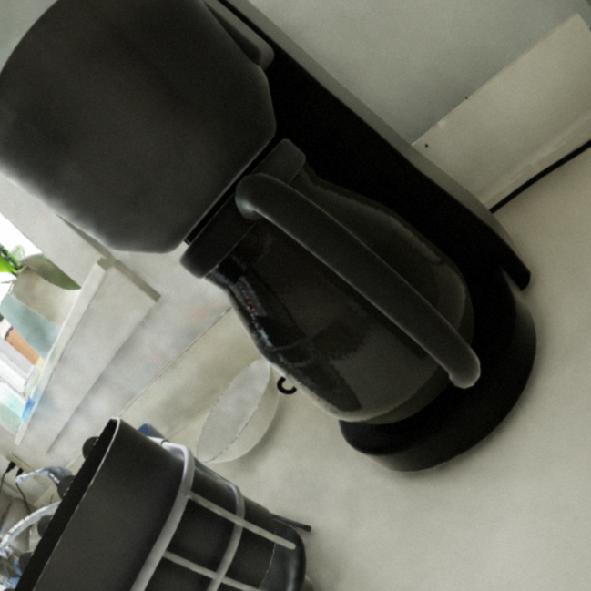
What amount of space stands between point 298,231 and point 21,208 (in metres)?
0.564

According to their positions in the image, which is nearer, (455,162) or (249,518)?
(249,518)

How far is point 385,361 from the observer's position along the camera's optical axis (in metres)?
0.198

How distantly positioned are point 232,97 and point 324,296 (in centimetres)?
9.4

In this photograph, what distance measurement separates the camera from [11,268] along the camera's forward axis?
64.0cm

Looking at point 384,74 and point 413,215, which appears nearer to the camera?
point 413,215

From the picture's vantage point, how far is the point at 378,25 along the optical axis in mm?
322

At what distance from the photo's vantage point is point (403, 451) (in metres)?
0.223

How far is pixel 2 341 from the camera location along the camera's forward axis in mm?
1114

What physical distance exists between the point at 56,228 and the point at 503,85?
0.559m

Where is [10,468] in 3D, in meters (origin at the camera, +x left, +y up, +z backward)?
(1.071, -0.636, -1.306)

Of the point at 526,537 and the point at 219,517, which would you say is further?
the point at 219,517

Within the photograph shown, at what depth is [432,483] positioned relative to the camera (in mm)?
225

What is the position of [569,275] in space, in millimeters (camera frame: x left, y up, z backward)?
(-171, 12, -236)

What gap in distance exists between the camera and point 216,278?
211 millimetres

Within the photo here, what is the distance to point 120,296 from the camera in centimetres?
57.9

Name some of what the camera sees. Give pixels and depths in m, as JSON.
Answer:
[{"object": "potted plant", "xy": [43, 291], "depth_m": 0.624}, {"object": "coffee maker", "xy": [348, 259], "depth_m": 0.140}, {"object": "white dish", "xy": [257, 384], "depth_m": 0.516}]

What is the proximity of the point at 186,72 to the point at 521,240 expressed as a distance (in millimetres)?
267
